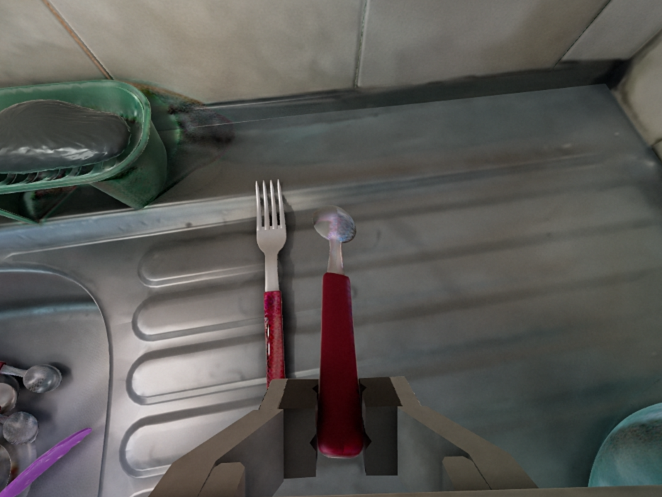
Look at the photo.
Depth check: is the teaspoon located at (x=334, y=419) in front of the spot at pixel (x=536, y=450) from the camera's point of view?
yes
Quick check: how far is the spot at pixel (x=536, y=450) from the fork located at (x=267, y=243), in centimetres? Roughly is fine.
24
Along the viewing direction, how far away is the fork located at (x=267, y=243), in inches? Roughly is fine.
8
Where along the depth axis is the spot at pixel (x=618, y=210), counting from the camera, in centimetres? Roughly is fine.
23
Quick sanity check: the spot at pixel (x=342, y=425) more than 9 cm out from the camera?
no
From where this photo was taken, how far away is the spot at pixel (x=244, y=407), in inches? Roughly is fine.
7
